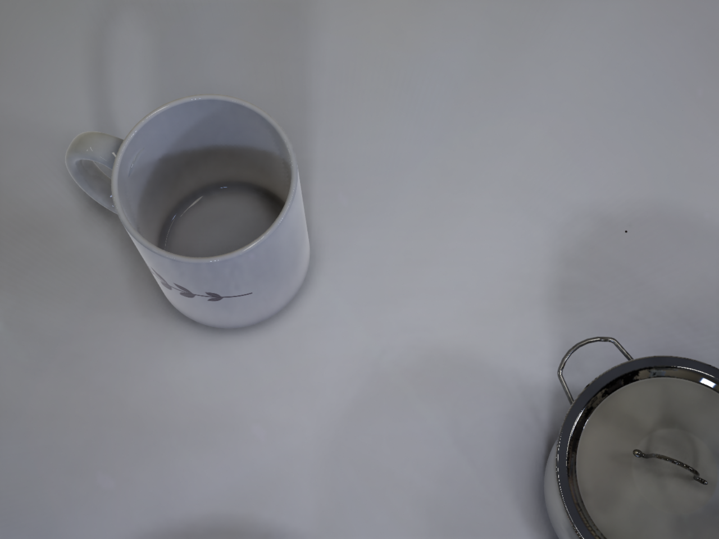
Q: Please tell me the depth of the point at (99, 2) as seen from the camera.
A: 59 cm
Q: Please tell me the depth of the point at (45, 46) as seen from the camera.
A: 58 cm
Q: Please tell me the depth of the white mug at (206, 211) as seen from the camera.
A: 54 cm
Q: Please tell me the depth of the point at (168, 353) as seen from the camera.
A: 52 cm
